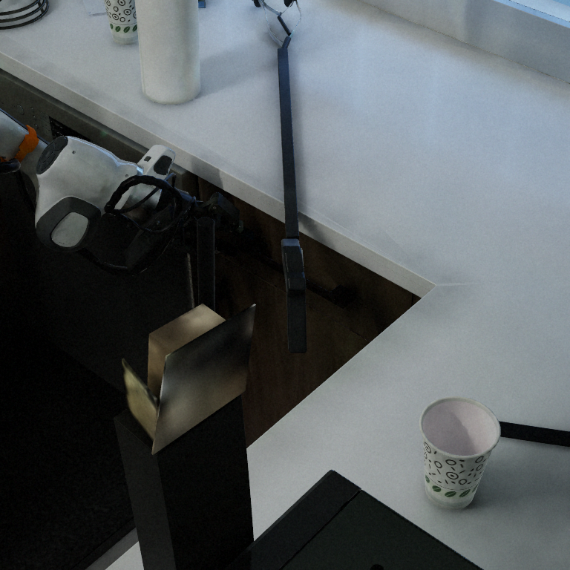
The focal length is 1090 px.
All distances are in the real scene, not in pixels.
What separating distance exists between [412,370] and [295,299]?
213 millimetres

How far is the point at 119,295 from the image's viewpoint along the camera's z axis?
2187 mm

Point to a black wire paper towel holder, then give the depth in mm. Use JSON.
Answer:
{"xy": [37, 1], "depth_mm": 2110}

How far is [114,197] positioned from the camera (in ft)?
4.958

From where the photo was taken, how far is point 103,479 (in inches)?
93.10

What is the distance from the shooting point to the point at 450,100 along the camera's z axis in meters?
1.904

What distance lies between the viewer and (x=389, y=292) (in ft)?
5.374

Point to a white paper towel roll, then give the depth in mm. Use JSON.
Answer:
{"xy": [168, 38], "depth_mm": 1808}

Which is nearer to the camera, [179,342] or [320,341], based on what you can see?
[179,342]

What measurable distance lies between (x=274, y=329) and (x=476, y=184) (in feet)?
1.443

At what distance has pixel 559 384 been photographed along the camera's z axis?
4.592 feet

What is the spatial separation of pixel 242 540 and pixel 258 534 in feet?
1.104

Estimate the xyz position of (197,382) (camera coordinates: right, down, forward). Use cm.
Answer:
(-5.9, 6.6, 74.6)

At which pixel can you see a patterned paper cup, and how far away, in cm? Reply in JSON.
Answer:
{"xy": [448, 482], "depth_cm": 121.0}

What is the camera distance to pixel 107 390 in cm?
256.0

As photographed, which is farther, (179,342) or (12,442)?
(12,442)

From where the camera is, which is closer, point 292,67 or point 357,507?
point 357,507

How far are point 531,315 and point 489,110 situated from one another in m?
0.512

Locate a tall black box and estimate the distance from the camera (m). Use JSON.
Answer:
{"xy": [185, 467], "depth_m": 0.786}

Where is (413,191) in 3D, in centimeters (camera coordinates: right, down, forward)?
(20.0, -14.5, 170.6)

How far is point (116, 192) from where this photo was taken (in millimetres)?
1509
